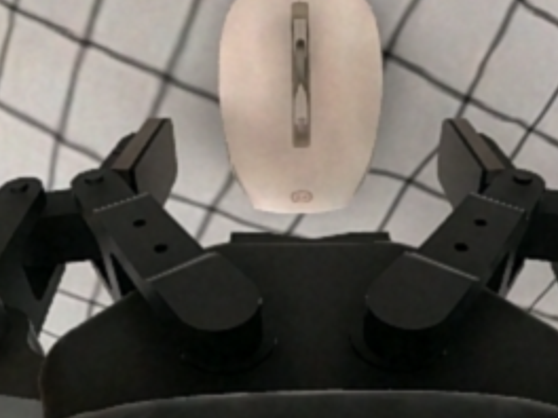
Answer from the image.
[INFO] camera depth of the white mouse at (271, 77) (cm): 15.6
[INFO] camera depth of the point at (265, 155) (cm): 16.9
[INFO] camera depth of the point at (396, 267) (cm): 7.1
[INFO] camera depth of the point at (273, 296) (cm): 7.9
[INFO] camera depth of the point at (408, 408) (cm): 3.1
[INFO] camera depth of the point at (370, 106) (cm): 16.5
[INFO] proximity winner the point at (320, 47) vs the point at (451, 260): point at (451, 260)
